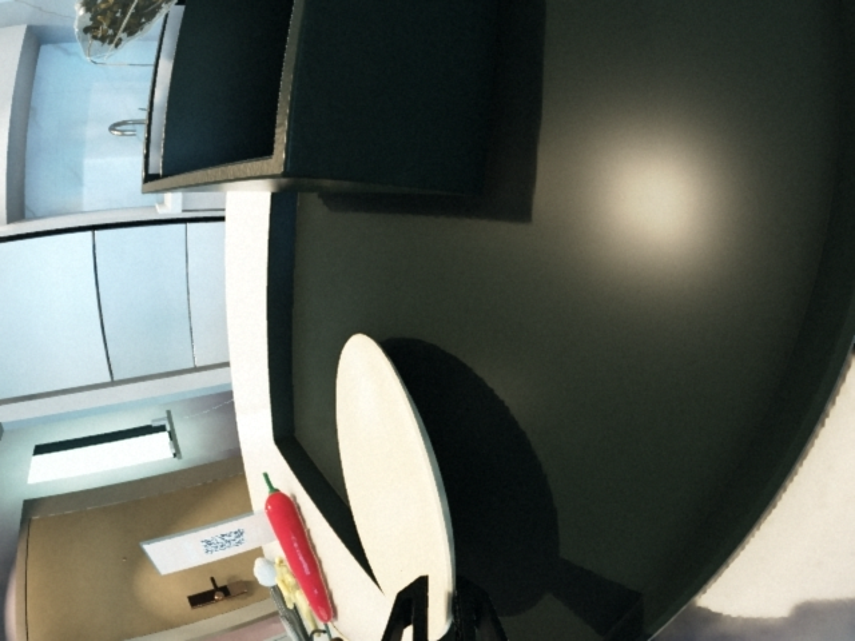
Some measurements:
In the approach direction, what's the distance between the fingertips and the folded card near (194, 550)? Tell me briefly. Approximately 19 centimeters.
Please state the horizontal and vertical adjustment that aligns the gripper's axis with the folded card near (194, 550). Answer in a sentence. In the gripper frame, pointing the fingers straight at the folded card near (194, 550) calls for a shift of 25 centimeters to the left and 22 centimeters down.
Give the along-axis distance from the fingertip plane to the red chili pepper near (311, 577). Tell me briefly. 16 centimeters more.
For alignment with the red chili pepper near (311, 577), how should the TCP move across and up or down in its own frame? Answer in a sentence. To center the red chili pepper near (311, 577) on the tool axis, the gripper moves 11 centimeters to the left and 19 centimeters down.
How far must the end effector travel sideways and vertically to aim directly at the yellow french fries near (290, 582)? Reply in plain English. Needs 17 centimeters to the left and 31 centimeters down to point at the yellow french fries near (290, 582).
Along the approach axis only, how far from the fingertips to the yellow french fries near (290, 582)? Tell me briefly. Something like 25 centimeters.
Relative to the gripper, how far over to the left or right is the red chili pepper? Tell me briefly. Close to 11 centimeters to the left.
